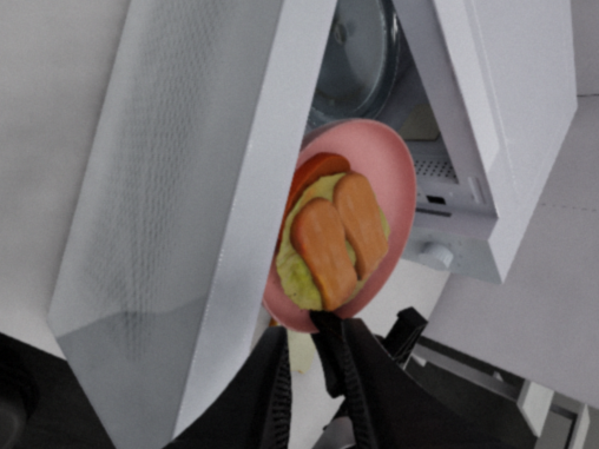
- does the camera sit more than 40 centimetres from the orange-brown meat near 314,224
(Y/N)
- N
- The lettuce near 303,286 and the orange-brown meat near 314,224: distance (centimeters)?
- 6.5 centimetres
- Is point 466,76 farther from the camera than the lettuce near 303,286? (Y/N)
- N
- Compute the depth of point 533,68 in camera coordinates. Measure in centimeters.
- 38.9 centimetres
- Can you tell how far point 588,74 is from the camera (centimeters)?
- 101.9 centimetres
